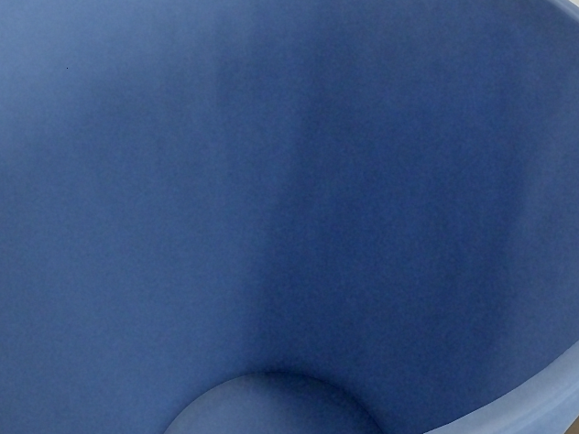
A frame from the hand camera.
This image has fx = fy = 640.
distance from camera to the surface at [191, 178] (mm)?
Roughly 117 mm
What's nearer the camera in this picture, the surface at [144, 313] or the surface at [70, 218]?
The surface at [70, 218]
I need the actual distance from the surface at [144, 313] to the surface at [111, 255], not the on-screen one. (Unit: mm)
Roughly 17 mm
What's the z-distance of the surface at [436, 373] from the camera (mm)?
Roughly 118 mm
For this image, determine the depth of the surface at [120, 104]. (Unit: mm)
Roughly 102 mm
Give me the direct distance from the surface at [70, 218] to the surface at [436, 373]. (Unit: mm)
Roughly 69 mm
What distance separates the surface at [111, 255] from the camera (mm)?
Roughly 115 mm
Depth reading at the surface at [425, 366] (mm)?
Roughly 121 mm
